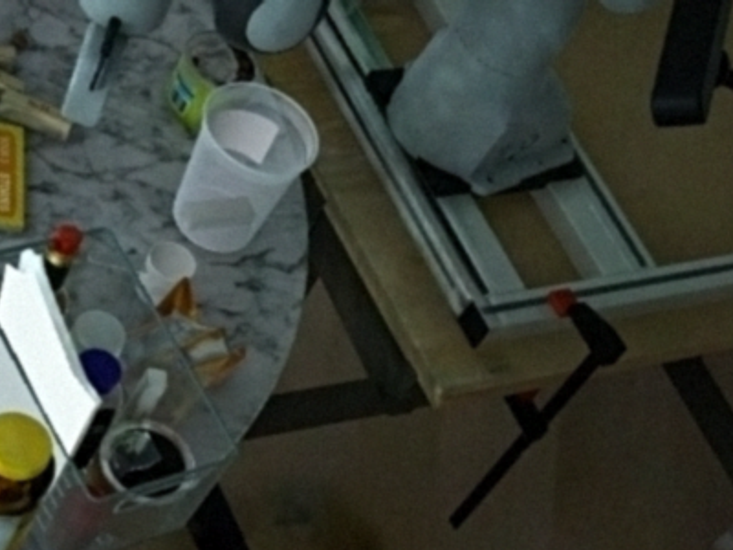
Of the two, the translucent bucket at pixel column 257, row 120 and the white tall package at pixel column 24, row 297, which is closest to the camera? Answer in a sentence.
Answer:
The white tall package is closest.
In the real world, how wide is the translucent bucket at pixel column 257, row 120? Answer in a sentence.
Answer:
My estimate is 0.10 meters.
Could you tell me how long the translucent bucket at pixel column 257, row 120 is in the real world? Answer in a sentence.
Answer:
It's 0.16 meters long.
